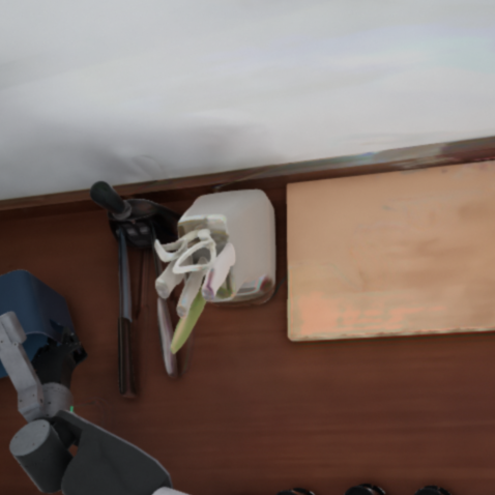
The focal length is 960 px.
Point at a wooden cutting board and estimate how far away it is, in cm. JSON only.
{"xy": [397, 226], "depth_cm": 136.7}
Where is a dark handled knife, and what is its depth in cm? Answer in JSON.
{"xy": [126, 345], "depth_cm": 145.4}
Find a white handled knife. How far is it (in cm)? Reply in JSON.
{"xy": [221, 274], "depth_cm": 119.0}
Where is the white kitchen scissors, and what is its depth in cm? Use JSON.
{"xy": [193, 235], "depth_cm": 125.1}
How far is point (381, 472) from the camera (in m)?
1.31
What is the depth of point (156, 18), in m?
1.05
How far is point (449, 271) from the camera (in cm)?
132.4
